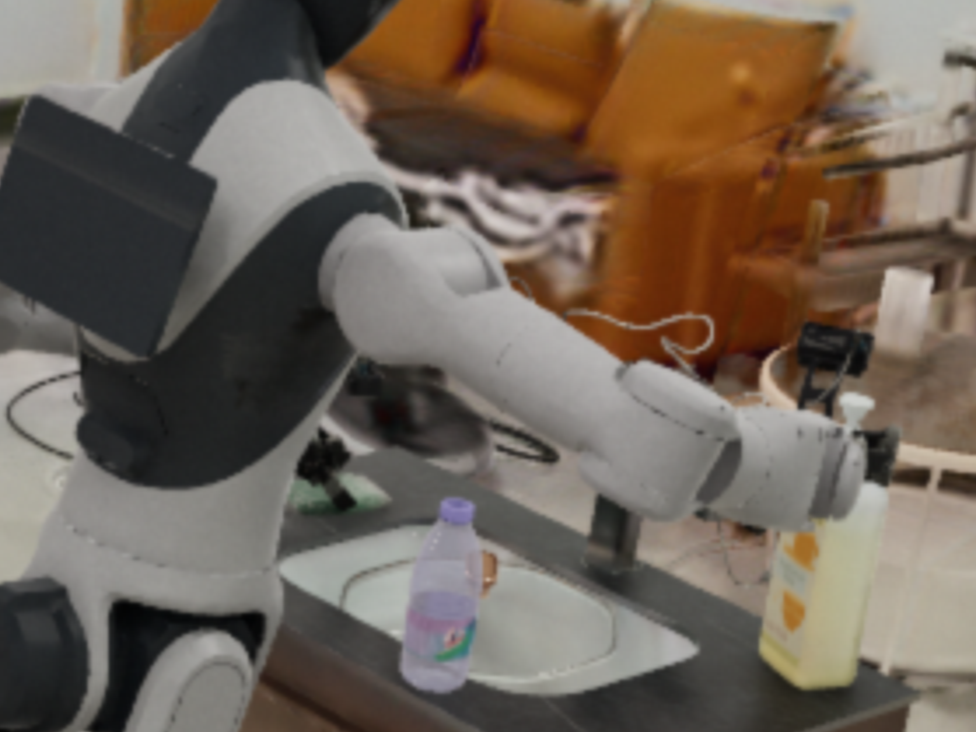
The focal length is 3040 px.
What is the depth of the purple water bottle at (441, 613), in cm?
314.8
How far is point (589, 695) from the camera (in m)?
3.124
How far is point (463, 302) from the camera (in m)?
2.632
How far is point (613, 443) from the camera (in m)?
2.518
